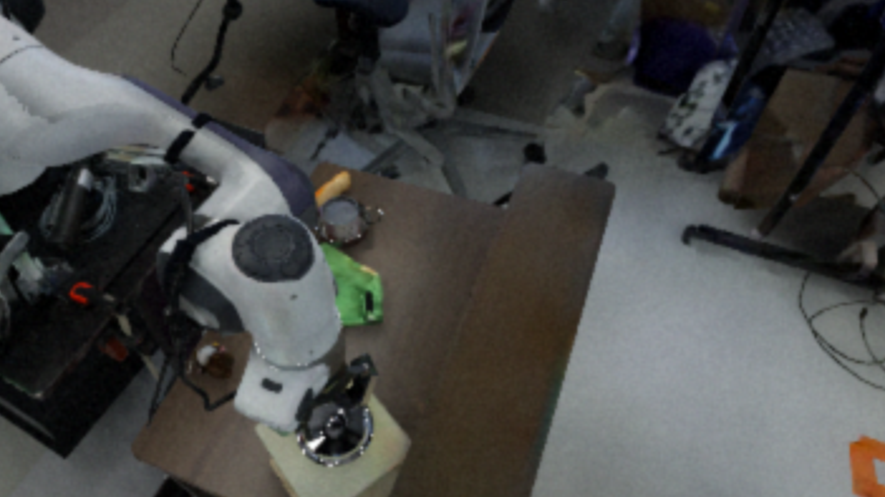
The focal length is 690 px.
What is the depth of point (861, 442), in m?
1.568
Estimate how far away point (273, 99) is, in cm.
262.4
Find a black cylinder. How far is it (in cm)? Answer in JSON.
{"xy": [74, 205], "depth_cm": 115.3}
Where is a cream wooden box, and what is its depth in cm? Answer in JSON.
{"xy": [361, 480], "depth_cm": 81.7}
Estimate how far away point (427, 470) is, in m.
0.801
